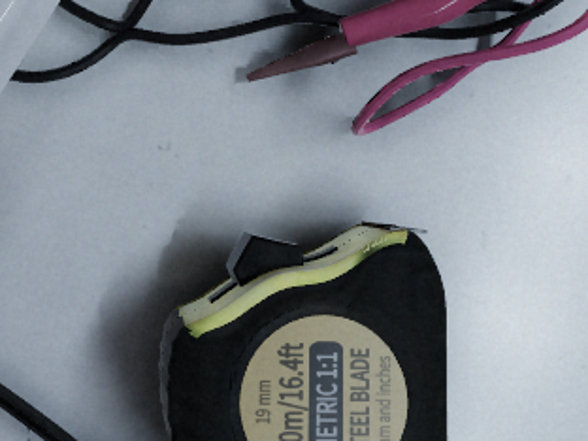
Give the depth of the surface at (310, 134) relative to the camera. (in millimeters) Approximately 233 millimeters.
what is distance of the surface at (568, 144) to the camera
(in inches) Approximately 9.8 inches.
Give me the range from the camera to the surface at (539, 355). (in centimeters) Approximately 24.9 centimeters.
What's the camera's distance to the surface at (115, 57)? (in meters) Approximately 0.219 meters.
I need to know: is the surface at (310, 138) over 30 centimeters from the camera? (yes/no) No.
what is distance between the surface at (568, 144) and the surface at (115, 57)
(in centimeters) Approximately 13.5 centimeters.
